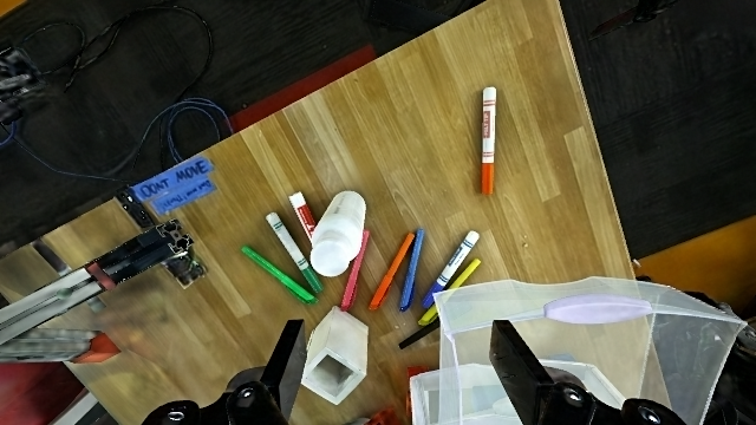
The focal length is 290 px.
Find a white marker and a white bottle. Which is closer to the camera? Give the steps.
White marker: at (282, 236), depth ≈ 41.8 cm
White bottle: at (349, 204), depth ≈ 33.9 cm
Compare the depths: 33.9 < 41.8
Closer to the camera: white bottle
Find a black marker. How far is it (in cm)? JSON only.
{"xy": [421, 334], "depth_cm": 46.4}
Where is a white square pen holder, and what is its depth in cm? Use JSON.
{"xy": [341, 373], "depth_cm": 43.2}
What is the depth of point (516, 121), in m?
0.39
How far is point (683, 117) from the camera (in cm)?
111.3
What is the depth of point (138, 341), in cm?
48.1
